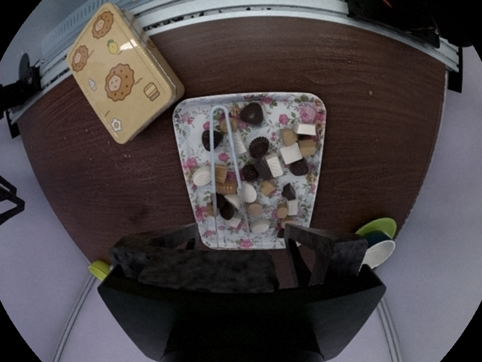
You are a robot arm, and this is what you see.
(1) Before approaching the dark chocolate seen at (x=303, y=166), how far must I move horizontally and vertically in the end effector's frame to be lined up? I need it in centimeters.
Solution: 9.3 cm right; 2.9 cm up
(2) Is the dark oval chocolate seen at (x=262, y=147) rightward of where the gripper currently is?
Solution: yep
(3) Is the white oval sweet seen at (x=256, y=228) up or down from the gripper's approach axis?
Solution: down
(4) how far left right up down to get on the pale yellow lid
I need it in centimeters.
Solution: 18.7 cm left; 17.7 cm up
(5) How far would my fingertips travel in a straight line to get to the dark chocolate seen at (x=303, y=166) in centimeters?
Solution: 16.4 cm
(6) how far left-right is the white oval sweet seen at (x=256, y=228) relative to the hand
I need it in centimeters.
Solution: 2.8 cm right
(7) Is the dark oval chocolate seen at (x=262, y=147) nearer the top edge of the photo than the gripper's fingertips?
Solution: yep
